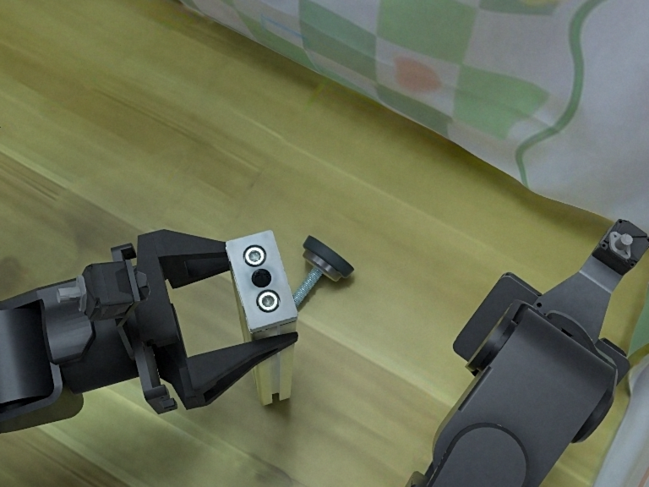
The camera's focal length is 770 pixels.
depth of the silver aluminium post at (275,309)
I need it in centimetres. approximately 46.9 cm
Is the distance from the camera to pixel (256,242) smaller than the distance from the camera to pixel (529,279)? yes
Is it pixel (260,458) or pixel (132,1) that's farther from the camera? pixel (132,1)
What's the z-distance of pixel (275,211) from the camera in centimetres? approximately 84.3 cm
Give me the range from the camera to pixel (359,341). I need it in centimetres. approximately 79.1 cm
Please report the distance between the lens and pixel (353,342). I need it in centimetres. approximately 79.1 cm
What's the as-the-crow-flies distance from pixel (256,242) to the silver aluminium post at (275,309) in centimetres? approximately 4.6 cm
